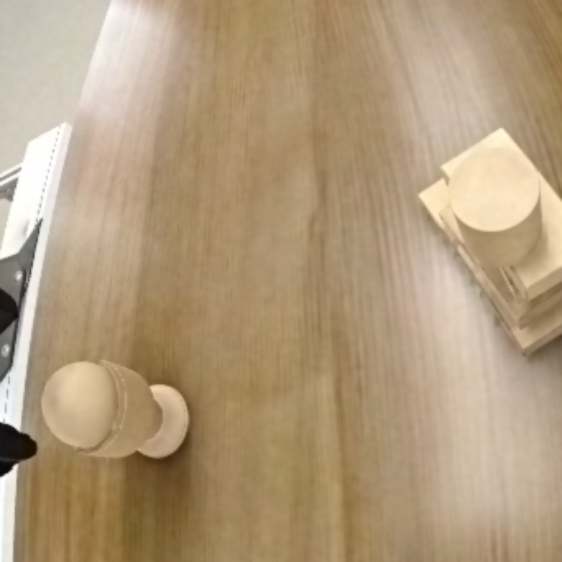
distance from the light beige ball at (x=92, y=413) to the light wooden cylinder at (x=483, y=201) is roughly 17.8 centimetres
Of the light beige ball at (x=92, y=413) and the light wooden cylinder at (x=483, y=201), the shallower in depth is the light wooden cylinder.
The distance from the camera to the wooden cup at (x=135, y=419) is 23.0 centimetres.
